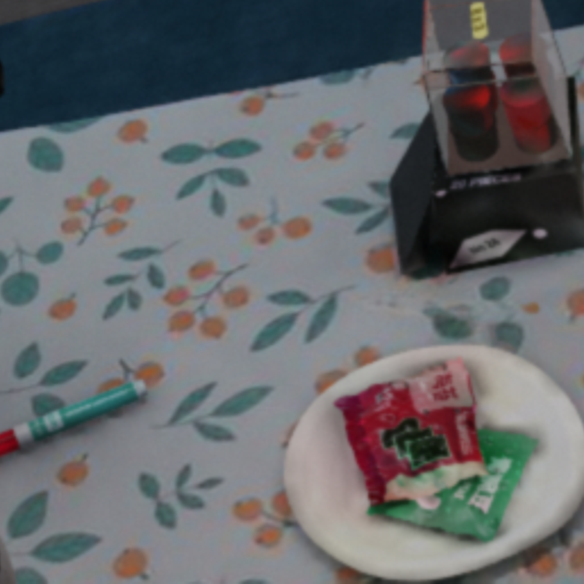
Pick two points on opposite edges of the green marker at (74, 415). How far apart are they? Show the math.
True span: about 10.1 cm
Opposite edges: (16, 438), (145, 387)
Span in pixels = sqrt((145 - 16)^2 + (438 - 387)^2) = 139 px
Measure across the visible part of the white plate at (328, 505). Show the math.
True span: about 21.1 cm
Opposite edges: (290, 510), (579, 414)
Span in pixels = sqrt((579 - 290)^2 + (510 - 414)^2) = 305 px
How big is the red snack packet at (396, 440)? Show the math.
True span: about 8.8 cm
Opposite edges: (354, 454), (474, 416)
Span in pixels = sqrt((474 - 354)^2 + (454 - 416)^2) = 126 px
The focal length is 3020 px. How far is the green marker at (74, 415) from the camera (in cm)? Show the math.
Distance from the camera = focal length * true span / span in pixels = 3020 * 10.1 / 139 = 219.4 cm
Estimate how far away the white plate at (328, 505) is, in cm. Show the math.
Distance from the camera = focal length * true span / span in pixels = 3020 * 21.1 / 305 = 208.9 cm
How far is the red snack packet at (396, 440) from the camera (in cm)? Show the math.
Distance from the camera = focal length * true span / span in pixels = 3020 * 8.8 / 126 = 210.9 cm
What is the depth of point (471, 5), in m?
2.174
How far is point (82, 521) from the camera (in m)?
2.148
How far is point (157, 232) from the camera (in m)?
2.347
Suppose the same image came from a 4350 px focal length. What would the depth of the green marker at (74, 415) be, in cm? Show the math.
Distance from the camera = focal length * true span / span in pixels = 4350 * 10.1 / 139 = 316.1 cm
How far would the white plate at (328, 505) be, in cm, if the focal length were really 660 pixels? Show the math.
Distance from the camera = focal length * true span / span in pixels = 660 * 21.1 / 305 = 45.7 cm
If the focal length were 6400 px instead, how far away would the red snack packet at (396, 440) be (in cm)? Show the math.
Distance from the camera = focal length * true span / span in pixels = 6400 * 8.8 / 126 = 447.0 cm
